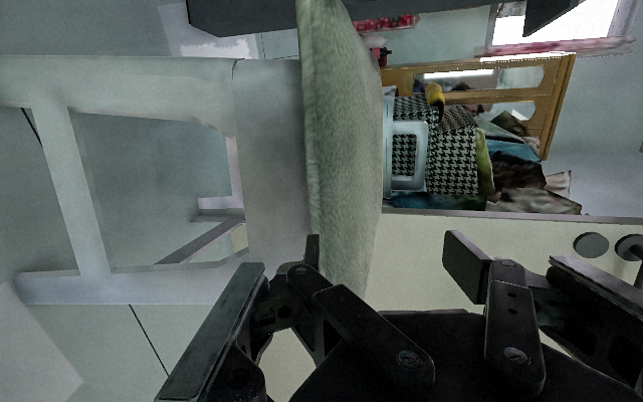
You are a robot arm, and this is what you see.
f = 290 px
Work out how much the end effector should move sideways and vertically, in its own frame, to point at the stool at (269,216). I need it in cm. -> left: 8.6; down: 2.7
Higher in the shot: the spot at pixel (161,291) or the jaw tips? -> the jaw tips
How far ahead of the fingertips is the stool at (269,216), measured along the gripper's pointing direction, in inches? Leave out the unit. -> 4.8
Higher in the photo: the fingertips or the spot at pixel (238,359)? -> the fingertips
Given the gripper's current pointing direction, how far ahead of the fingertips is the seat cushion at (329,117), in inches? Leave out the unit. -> 2.7
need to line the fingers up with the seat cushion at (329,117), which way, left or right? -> left
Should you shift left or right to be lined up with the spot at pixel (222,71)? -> left
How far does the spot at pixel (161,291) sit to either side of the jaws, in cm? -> left: 22.3
